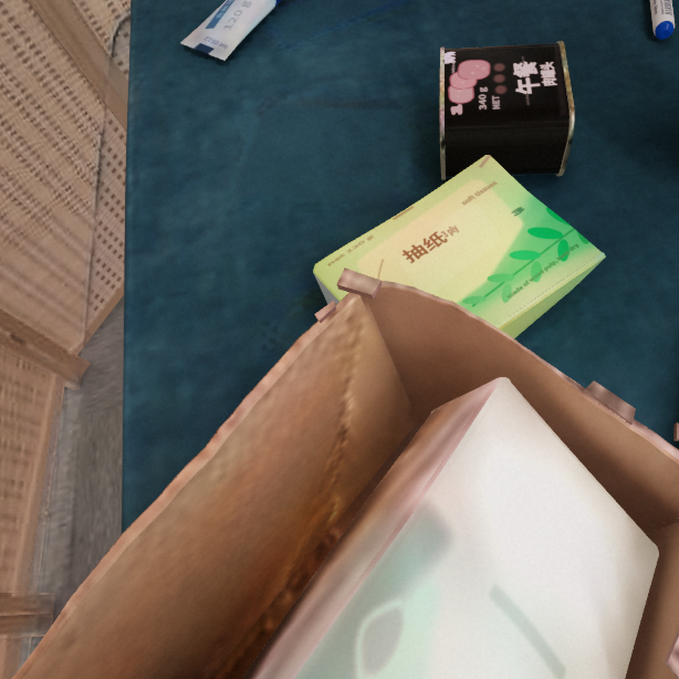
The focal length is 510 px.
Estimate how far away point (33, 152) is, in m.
0.927
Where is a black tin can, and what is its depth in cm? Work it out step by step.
Pixel: (521, 112)
Opposite edges: (439, 112), (573, 107)
Span in pixels = sqrt((573 - 439)**2 + (112 - 107)**2) = 134 px
True span ~ 8.7 cm
Depth = focal length * true span / span in pixels = 510 * 8.7 / 134 = 33.1 cm
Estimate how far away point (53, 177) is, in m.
0.976
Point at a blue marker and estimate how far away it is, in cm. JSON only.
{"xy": [661, 30], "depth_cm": 42.5}
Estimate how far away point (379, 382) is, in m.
0.224
